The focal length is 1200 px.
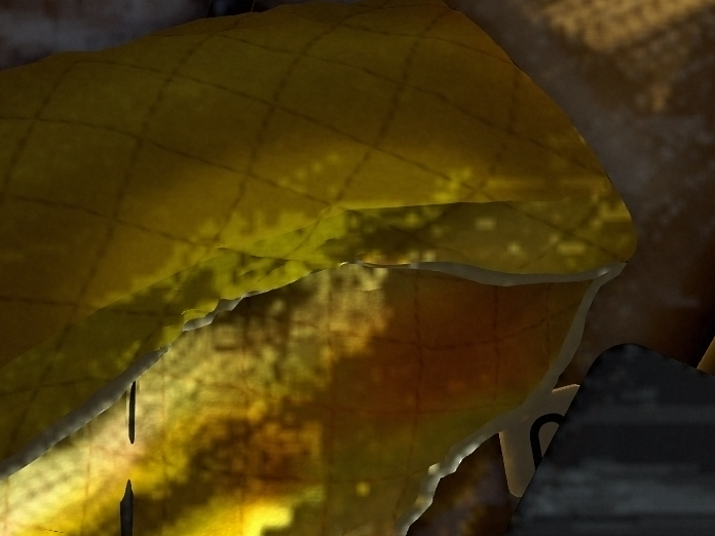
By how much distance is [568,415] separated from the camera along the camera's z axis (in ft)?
0.608

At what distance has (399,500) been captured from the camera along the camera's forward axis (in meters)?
0.199

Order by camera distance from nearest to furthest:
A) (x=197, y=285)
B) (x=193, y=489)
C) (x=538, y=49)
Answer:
(x=197, y=285), (x=193, y=489), (x=538, y=49)

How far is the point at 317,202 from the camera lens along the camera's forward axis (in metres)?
0.187

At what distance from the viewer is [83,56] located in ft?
0.613

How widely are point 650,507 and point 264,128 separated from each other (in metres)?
0.086

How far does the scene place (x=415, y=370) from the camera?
20.7 cm

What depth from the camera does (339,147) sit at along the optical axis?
18.8 cm

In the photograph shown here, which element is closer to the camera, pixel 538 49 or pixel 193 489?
pixel 193 489

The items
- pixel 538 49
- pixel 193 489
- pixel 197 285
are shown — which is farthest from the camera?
pixel 538 49

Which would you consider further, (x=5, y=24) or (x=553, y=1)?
(x=553, y=1)

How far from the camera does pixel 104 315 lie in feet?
0.566

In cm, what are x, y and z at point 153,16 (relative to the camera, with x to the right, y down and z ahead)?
(-3.6, -4.4, 21.4)

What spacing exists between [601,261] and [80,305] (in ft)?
0.296

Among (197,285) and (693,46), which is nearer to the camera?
(197,285)

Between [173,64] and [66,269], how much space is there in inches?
1.44

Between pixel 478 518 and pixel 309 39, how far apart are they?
10.1 centimetres

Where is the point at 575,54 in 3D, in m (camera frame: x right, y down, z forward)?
(0.043, -0.042, 0.237)

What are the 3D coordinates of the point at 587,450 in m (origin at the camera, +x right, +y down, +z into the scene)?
(0.036, 0.029, 0.188)

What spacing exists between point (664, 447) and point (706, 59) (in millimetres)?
95

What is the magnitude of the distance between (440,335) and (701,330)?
6.9 cm

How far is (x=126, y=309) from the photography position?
0.573ft

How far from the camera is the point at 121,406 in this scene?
19.2 cm
